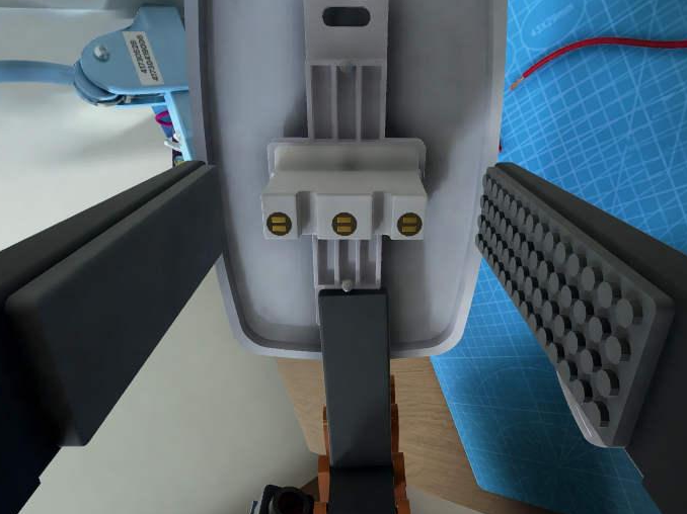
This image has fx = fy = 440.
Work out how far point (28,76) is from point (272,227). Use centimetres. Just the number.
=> 39.3
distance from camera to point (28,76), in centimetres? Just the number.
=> 37.2
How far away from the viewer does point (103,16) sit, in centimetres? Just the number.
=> 42.6
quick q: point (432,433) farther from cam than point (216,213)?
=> yep
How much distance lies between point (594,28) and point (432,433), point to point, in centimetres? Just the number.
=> 42.6
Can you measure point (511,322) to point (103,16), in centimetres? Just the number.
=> 47.1
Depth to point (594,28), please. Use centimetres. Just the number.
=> 25.4
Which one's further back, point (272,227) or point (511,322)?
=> point (511,322)
